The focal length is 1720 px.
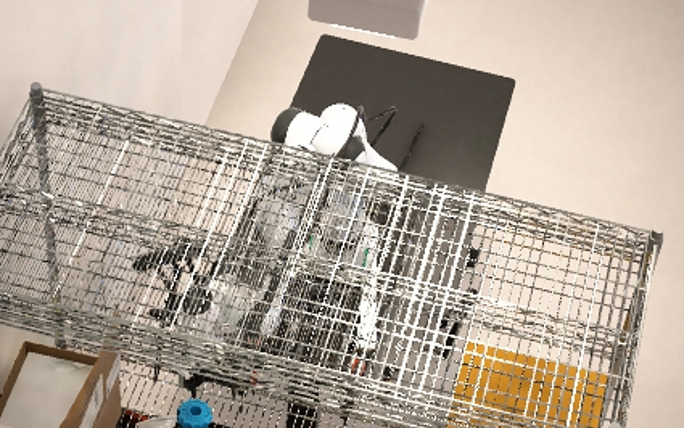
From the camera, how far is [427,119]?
4836mm

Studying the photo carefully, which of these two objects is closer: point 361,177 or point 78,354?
point 361,177

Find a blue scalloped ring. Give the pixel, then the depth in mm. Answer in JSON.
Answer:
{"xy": [195, 419], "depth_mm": 4114}

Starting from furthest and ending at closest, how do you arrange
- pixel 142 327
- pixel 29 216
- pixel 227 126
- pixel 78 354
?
pixel 227 126 → pixel 78 354 → pixel 29 216 → pixel 142 327

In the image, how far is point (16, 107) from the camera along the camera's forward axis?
12.450 feet

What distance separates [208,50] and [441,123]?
1.076 m

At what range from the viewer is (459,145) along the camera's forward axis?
15.675 ft

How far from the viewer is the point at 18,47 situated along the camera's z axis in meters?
3.713

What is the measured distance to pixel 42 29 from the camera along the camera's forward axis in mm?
3849

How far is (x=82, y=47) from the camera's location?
164.89 inches

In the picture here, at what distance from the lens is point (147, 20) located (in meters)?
4.733

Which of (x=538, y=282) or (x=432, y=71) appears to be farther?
(x=538, y=282)

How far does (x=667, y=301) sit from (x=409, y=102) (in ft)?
3.762

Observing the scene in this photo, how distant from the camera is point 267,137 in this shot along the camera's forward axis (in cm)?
576.7

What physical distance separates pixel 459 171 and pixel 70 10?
1.236 m

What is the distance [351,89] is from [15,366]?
4.582ft

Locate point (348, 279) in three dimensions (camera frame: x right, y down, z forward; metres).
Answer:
(0.013, 0.130, 3.424)

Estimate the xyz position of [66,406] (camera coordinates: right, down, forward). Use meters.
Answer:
(-0.630, 0.440, 3.933)
